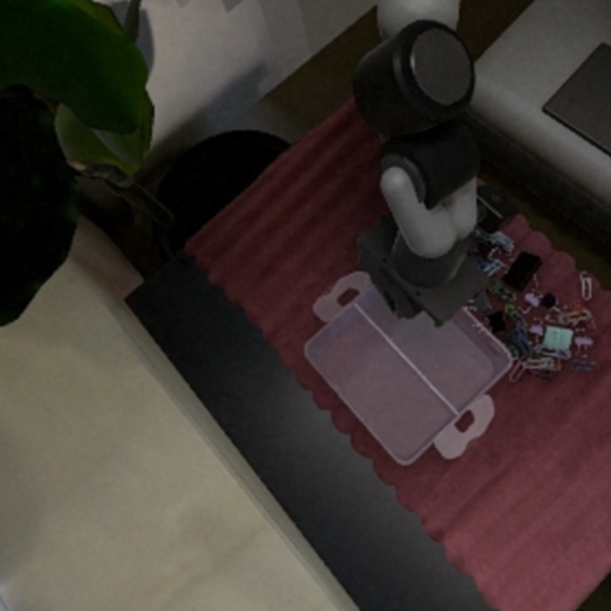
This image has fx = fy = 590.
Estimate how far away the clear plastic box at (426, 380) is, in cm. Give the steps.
True span ≈ 19.4 cm
Opposite edges: (332, 286), (480, 435)
Span in the image = sqrt((480 - 332)^2 + (435 - 286)^2) = 210 px
Depth = focal length * true span / span in the image = 590 * 19.4 / 210 = 54.5 cm
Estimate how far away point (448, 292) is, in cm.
48.5
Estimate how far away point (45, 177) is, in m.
0.412
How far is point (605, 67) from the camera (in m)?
0.867
